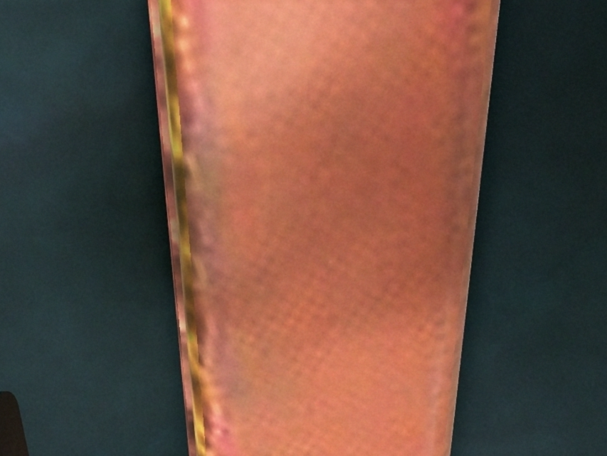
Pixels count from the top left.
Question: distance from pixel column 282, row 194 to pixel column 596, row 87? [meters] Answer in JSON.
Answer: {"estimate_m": 0.059}

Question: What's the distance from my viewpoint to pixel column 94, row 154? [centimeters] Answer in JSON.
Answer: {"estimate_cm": 11.2}

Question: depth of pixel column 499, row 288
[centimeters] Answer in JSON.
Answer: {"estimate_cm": 12.4}

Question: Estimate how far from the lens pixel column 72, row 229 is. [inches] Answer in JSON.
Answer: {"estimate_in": 4.6}

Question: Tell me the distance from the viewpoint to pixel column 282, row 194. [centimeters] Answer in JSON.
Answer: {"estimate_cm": 8.9}

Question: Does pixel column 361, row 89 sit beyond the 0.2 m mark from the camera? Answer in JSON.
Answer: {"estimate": false}

